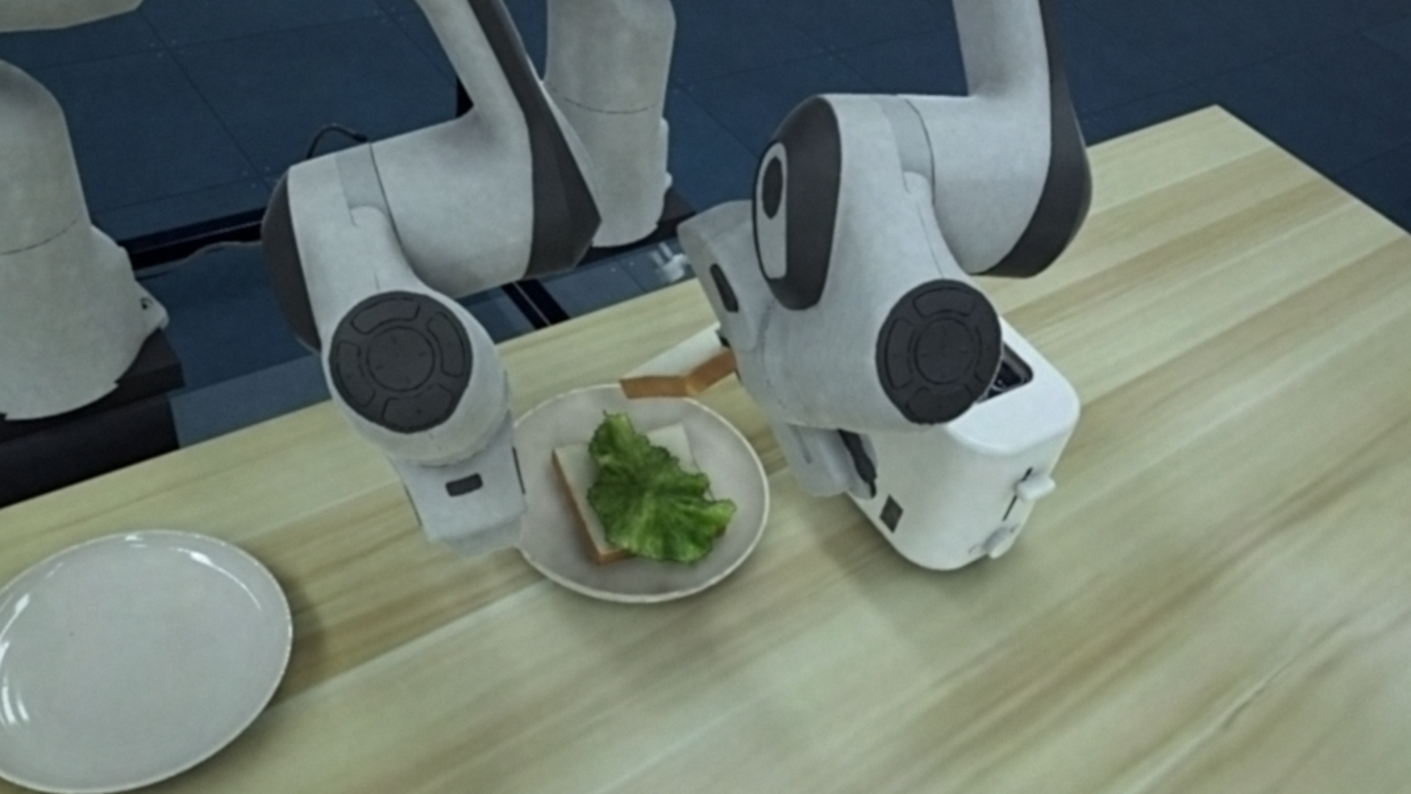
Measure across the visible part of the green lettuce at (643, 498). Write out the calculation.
True span ≈ 12.0 cm
Edge pixels: (591, 458), (711, 550)
Span in pixels = √((711 - 591)² + (550 - 458)²) = 151 px
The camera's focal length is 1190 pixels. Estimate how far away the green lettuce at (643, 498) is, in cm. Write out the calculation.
Distance from the camera = focal length × true span / span in pixels = 1190 × 12.0 / 151 = 94.6 cm
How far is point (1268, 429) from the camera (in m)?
1.195
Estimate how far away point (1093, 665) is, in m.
0.938
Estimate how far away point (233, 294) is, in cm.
201.1
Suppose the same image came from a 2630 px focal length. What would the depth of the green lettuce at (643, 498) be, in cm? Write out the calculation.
Distance from the camera = focal length × true span / span in pixels = 2630 × 12.0 / 151 = 209.0 cm
